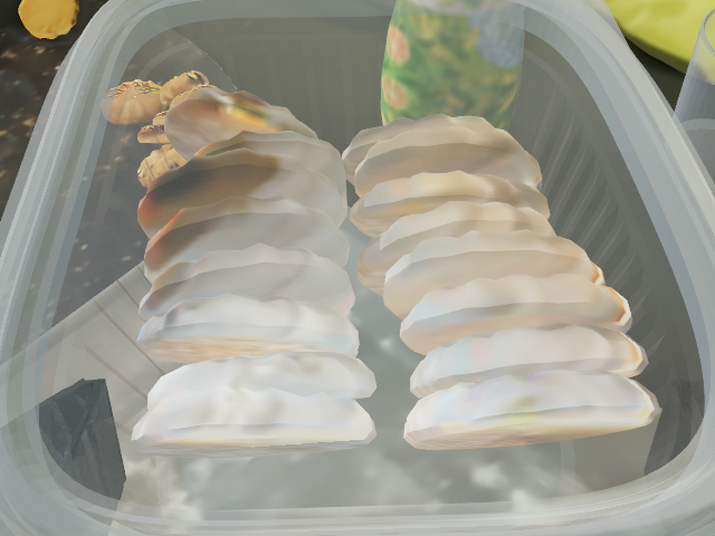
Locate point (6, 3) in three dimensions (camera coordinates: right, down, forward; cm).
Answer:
(-25.0, -18.8, 53.5)

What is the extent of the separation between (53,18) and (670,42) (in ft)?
1.39

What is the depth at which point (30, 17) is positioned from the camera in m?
0.52

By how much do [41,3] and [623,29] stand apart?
40.2 centimetres

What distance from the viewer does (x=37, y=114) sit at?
1.565ft

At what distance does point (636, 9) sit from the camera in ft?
1.70

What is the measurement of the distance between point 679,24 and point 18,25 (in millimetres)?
461

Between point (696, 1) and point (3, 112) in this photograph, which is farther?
point (696, 1)

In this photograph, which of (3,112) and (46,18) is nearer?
(3,112)

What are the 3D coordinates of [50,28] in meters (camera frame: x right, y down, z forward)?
(-0.212, -0.166, 0.521)

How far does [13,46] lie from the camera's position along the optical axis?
52.0cm

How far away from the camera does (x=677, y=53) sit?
50.8cm

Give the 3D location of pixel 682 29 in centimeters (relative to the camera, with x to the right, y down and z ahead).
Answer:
(22.1, -16.3, 51.4)

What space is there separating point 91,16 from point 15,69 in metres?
0.07

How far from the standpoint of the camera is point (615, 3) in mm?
518

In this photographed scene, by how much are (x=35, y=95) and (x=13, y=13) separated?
9.0 cm

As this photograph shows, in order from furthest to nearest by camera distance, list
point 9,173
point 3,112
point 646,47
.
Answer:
point 646,47 → point 3,112 → point 9,173

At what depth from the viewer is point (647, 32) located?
514 millimetres

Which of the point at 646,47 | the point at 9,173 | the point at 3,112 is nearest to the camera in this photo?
the point at 9,173

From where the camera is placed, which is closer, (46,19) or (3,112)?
(3,112)

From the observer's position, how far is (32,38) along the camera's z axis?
20.68 inches

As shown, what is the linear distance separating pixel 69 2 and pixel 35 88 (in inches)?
2.94

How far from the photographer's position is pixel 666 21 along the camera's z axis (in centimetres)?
51.6
